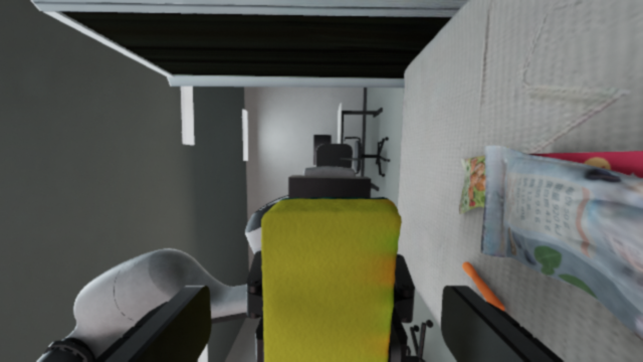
What's the distance to pixel (607, 110) from the camera position? -> Around 190 mm
What's the distance to pixel (495, 219) from the camera position? -> Around 239 mm
What's the distance to pixel (411, 283) from the camera position? -> Around 165 mm
What's the distance to pixel (454, 20) from the camera position? -> Around 422 mm
